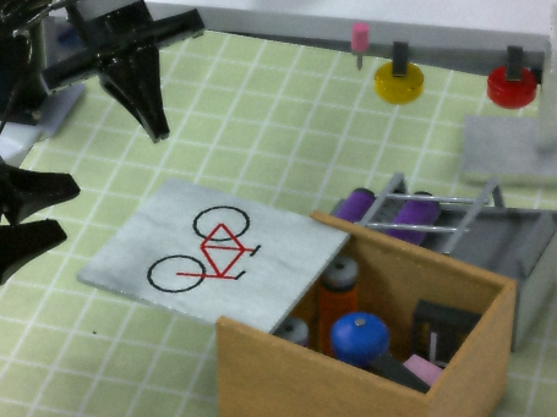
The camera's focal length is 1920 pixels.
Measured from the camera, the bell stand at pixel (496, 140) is 1.84 m away.
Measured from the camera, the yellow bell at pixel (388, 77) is 1.79 m away.
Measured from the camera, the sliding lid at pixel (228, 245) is 1.57 m away.
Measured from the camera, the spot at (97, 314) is 1.67 m away.
